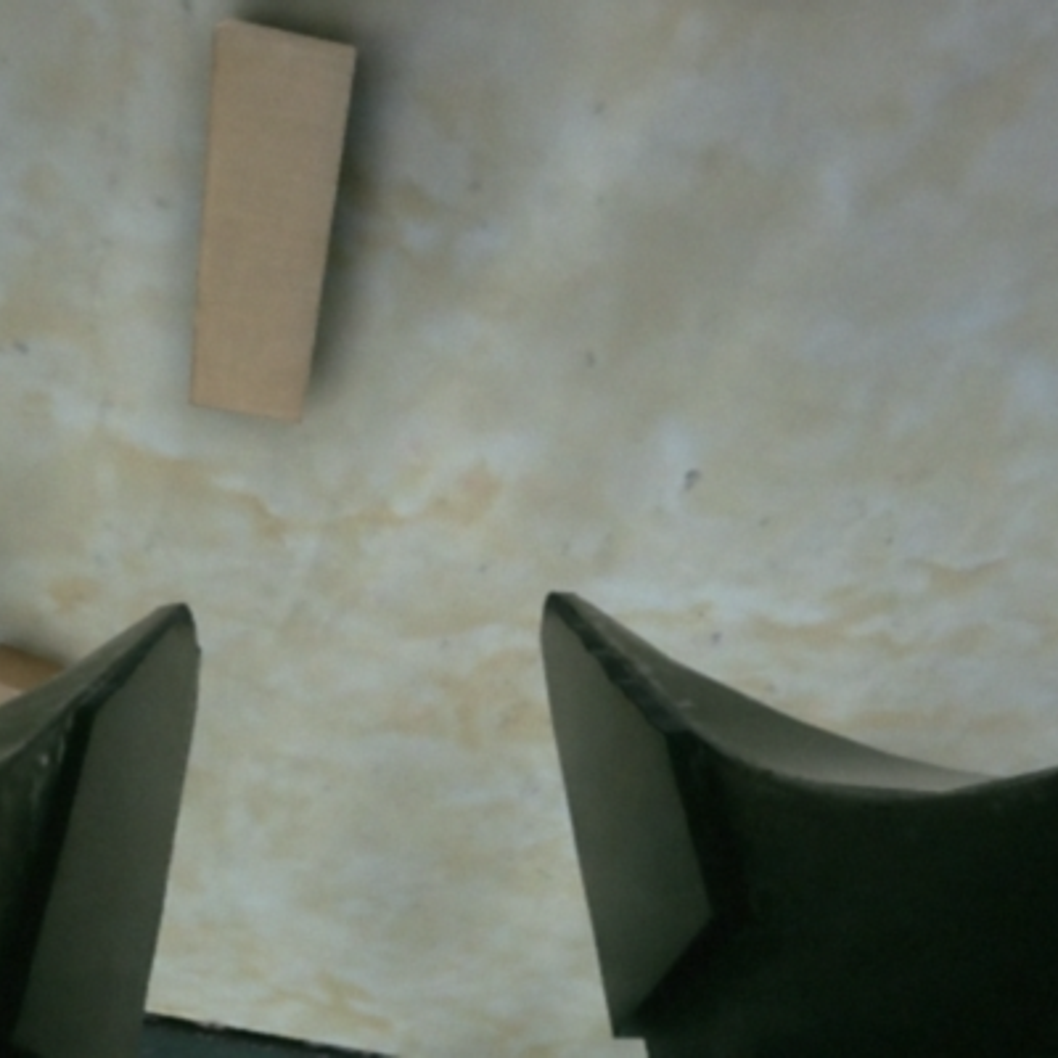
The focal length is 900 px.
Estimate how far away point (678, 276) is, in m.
0.20
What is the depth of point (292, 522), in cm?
23.7
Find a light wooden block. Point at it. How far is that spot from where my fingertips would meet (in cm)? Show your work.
Where the fingertips would meet: at (367, 590), depth ≈ 14.2 cm
Light wooden block: at (260, 210), depth ≈ 17.7 cm
Ahead = object depth - fingertip depth = 17.7 - 14.2 = 3.5 cm
Right of the fingertips ≈ -2.3 cm
Down from the fingertips ≈ -7.3 cm
Distance = sqrt(ahead^2 + right^2 + down^2) = sqrt(3.5^2 + (-2.3)^2 + (-7.3)^2) = 8.4 cm
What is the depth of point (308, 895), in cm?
32.9
